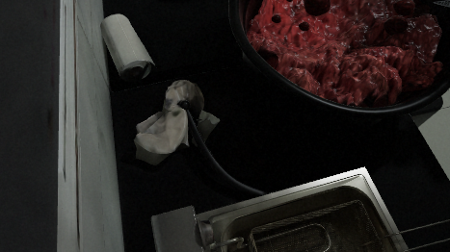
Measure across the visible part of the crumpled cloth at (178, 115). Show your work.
True size: about 23.4 cm
Edge pixels: (141, 160), (200, 90)
Apparent size = sqrt((200 - 141)^2 + (160 - 90)^2) = 92 px
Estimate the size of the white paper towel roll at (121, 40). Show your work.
True size: about 20.5 cm
Edge pixels: (109, 15), (141, 78)
Apparent size = sqrt((141 - 109)^2 + (78 - 15)^2) = 71 px
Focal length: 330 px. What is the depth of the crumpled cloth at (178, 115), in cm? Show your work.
Distance = focal length * true size / apparent size = 330 * 23.4 / 92 = 83.9 cm
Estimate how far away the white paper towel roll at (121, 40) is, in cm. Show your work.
Distance = focal length * true size / apparent size = 330 * 20.5 / 71 = 95.3 cm
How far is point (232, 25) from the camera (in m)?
0.739
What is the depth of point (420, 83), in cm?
72.0
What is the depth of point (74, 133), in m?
0.476
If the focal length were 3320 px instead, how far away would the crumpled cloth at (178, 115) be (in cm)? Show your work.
Distance = focal length * true size / apparent size = 3320 * 23.4 / 92 = 844.4 cm
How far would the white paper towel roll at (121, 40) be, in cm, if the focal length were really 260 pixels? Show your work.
Distance = focal length * true size / apparent size = 260 * 20.5 / 71 = 75.1 cm
